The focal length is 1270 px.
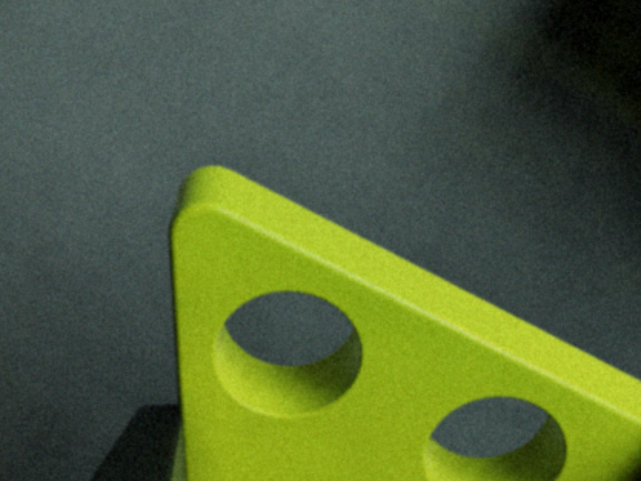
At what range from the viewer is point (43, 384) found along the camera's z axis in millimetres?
175

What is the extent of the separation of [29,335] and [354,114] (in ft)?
0.176

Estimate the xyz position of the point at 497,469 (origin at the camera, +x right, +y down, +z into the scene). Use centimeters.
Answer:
(1.7, 2.3, 12.5)

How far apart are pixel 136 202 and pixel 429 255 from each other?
0.039 m

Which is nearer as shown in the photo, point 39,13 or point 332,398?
point 332,398

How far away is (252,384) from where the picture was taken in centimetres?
11.7

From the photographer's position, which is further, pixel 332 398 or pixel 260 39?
pixel 260 39

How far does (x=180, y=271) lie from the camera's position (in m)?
0.108

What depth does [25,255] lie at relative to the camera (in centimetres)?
16.5

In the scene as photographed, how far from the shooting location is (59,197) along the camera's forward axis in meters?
0.161

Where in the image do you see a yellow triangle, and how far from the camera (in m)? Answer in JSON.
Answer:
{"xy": [231, 414], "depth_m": 0.115}

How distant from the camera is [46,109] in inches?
6.14

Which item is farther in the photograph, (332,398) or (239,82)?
(239,82)

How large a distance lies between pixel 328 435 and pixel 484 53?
0.190ft

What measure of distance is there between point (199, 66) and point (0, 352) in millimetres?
50

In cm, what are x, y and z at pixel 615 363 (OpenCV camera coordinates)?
(4.0, 1.7, 17.3)

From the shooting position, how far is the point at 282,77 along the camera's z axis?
6.07 inches

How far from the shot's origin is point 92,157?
0.521 ft
